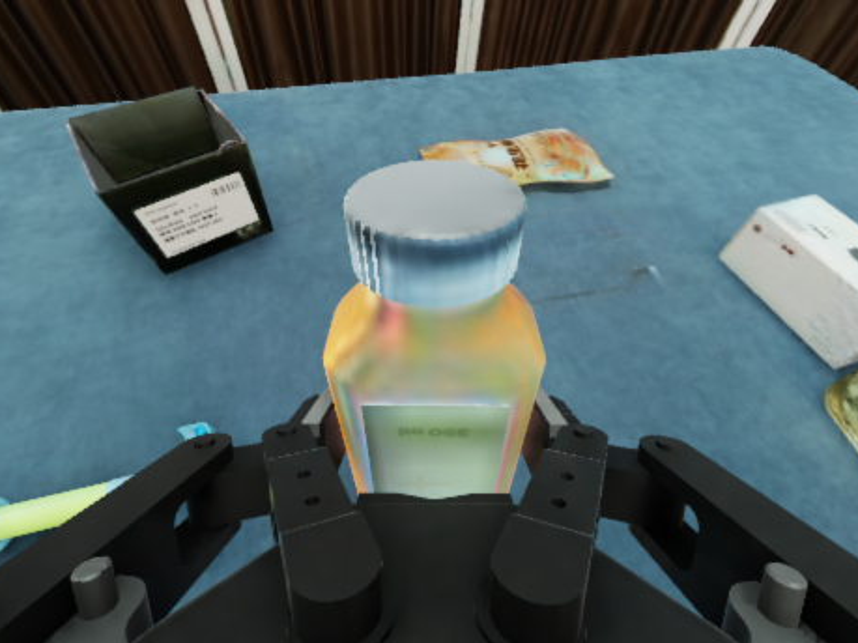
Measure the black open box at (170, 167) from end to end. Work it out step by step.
Real size: about 13.8 cm
Endpoints: (142, 99), (207, 257)
Size in the image = sqrt((207 - 142)^2 + (257 - 99)^2) = 171 px
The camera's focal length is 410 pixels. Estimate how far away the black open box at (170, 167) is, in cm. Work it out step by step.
Depth = focal length * real size / size in the image = 410 * 13.8 / 171 = 33.1 cm
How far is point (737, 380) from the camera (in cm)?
30.1
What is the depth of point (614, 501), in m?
0.10
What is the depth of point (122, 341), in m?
0.30
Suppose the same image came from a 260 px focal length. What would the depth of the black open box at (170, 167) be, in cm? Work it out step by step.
Depth = focal length * real size / size in the image = 260 * 13.8 / 171 = 21.0 cm
